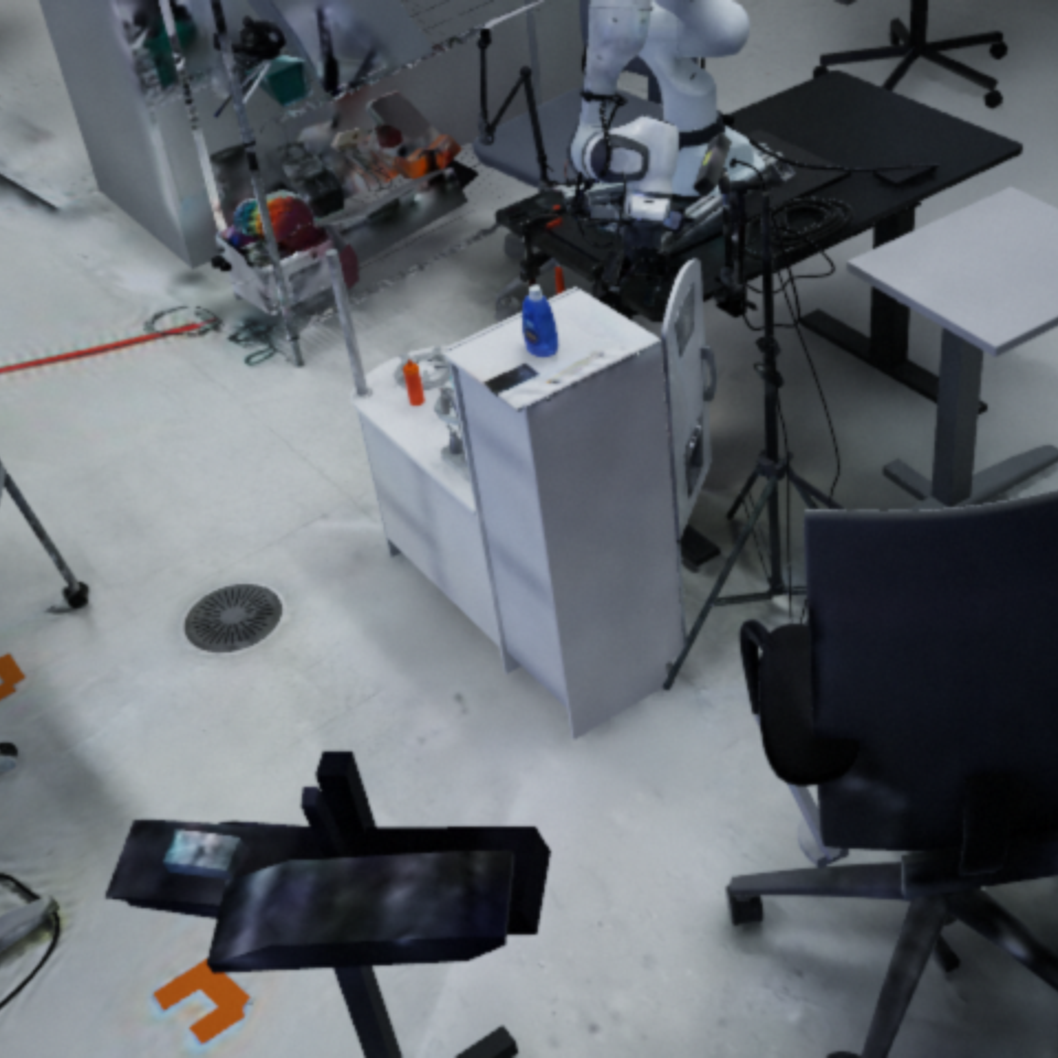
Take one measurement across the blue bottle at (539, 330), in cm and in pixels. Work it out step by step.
Actual span ≈ 10.4 cm
Edges: (536, 299), (543, 356)
Span in the image = √((543 - 536)² + (356 - 299)²) = 57 px
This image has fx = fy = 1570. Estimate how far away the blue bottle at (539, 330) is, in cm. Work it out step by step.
Distance = focal length · actual span / span in the image = 1570 · 10.4 / 57 = 286.5 cm
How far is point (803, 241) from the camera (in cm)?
317.4
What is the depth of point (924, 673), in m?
2.030
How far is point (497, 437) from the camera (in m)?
2.854
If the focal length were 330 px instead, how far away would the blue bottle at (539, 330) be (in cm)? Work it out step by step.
Distance = focal length · actual span / span in the image = 330 · 10.4 / 57 = 60.2 cm
